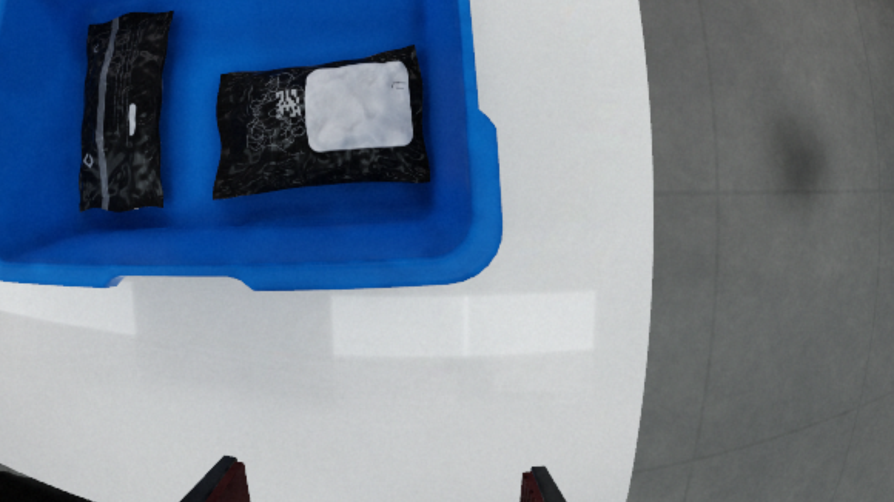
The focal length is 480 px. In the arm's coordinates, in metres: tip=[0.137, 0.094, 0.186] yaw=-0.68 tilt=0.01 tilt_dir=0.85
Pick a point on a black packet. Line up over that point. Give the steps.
Black packet: at (383, 122)
Where the gripper would land: (403, 352)
Offset right in the picture ≈ -0.011 m
Offset up in the picture ≈ 0.139 m
Picture right, in the arm's axes = (cos(yaw), sin(yaw)) = (cos(-0.68), sin(-0.68)) = (0.778, -0.629)
Picture up, in the arm's axes = (-sin(yaw), cos(yaw)) = (0.629, 0.778)
Move = offset right × picture right + offset up × picture up = -0.011 × (0.778, -0.629) + 0.139 × (0.629, 0.778) = (0.079, 0.115) m
New position = tip + move = (0.137, 0.094) + (0.079, 0.115) = (0.216, 0.209) m
Length of the move = √(0.079² + 0.115²) = 0.140 m
Lined up to begin with (within 0.02 m)? 0.140 ≥ 0.02, so no
